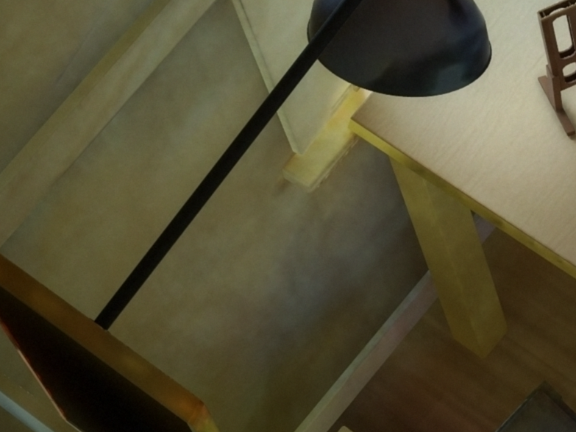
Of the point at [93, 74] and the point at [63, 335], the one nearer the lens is the point at [63, 335].
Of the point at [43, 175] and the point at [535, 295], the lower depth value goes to the point at [43, 175].
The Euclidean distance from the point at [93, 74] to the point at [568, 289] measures 1.4 m.
